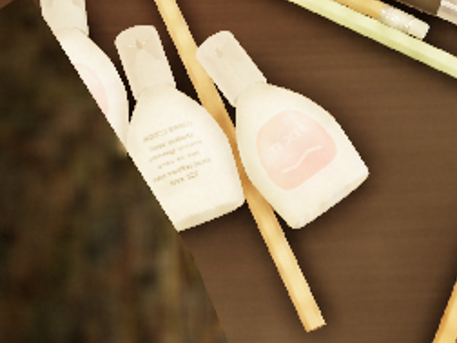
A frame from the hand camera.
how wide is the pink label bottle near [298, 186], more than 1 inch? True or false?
true
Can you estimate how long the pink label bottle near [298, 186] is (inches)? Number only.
2
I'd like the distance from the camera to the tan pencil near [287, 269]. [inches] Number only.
14
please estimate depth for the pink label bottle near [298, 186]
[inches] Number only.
14
